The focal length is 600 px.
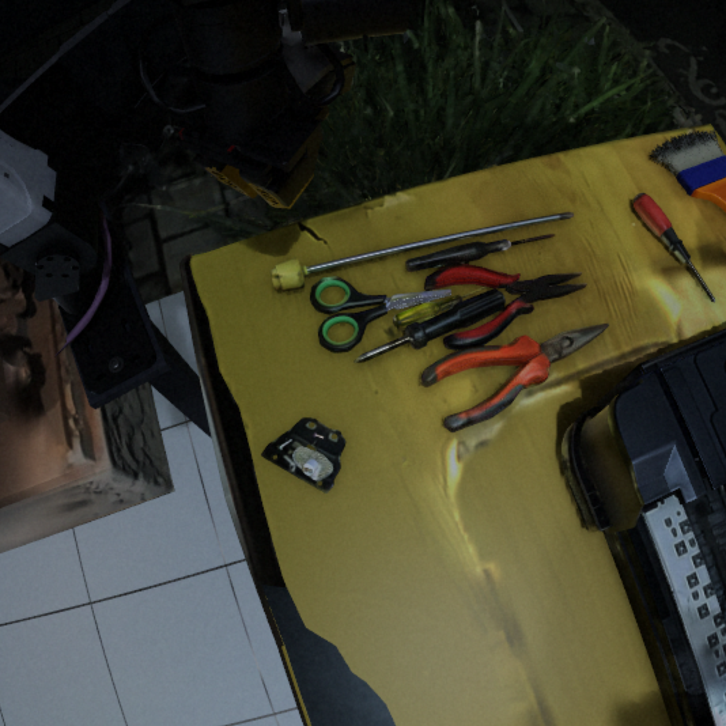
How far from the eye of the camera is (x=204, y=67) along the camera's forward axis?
303mm

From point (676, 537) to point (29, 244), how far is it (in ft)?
1.74

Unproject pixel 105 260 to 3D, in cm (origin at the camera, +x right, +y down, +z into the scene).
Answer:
(-21.9, -8.8, 47.6)

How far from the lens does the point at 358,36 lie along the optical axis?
30.5 centimetres

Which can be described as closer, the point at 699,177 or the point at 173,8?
the point at 173,8

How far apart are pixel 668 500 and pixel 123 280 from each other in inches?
19.78

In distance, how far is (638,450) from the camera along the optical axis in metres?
0.37

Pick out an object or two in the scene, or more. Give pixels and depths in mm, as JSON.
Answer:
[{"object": "orange handled paint brush", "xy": [717, 174], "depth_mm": 561}, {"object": "black metal bracket plate", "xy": [283, 458], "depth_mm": 483}, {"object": "orange handled pliers", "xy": [528, 359], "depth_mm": 497}, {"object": "black handled screwdriver", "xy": [416, 331], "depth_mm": 497}, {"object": "red handled pliers", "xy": [522, 305], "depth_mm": 514}]

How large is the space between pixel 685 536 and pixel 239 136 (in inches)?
16.82

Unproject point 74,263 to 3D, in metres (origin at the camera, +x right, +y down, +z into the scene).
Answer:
(-0.217, -0.076, 0.414)

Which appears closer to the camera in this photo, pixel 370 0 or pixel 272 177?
pixel 370 0

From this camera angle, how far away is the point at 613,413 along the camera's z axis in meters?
0.38

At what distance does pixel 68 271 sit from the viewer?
0.42 metres

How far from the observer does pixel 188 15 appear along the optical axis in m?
0.27

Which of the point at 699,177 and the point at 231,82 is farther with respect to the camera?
the point at 699,177

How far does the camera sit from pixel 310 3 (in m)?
0.28

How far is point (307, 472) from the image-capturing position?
1.537ft

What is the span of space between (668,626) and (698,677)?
0.172 feet
